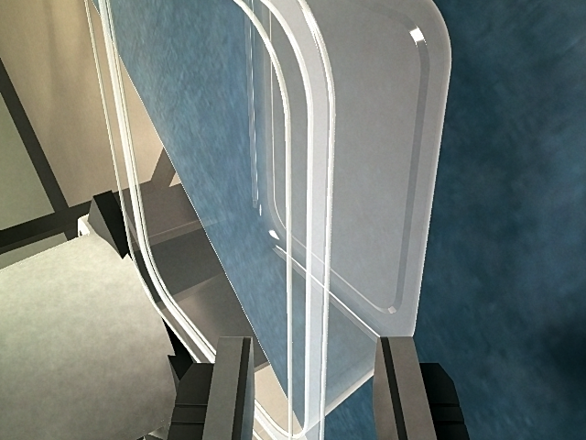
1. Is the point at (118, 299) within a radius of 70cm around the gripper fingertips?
Yes
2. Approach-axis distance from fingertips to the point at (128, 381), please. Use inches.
Around 8in to go.
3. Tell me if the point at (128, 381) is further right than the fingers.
No
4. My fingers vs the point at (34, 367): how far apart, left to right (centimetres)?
16cm to the left, more or less.
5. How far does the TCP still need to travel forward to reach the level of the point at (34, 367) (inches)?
Approximately 8in.
